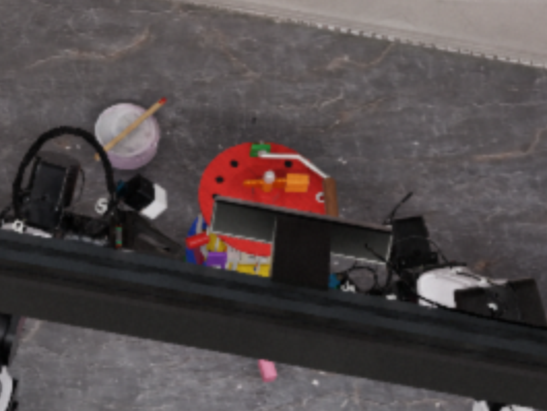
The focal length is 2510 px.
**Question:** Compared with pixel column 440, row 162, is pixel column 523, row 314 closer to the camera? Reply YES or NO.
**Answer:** YES.

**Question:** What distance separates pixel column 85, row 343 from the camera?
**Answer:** Approx. 10.5 ft.

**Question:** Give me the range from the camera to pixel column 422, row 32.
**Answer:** Approx. 11.6 ft.

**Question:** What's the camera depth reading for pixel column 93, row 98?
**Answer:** Approx. 11.2 ft.

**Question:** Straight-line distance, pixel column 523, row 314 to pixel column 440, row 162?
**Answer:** Approx. 2.1 ft.

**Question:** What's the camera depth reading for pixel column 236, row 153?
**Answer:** Approx. 10.4 ft.

